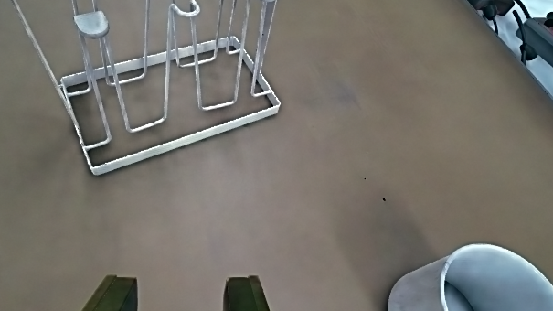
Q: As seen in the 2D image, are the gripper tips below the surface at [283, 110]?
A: yes
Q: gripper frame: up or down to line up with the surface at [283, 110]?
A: up
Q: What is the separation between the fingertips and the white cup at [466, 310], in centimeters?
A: 29.0 cm
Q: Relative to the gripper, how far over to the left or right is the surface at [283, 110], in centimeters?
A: 10.8 cm to the right
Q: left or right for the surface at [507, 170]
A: right
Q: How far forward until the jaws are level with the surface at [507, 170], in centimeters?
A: 21.5 cm
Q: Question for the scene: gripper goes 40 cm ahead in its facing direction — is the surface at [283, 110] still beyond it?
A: no
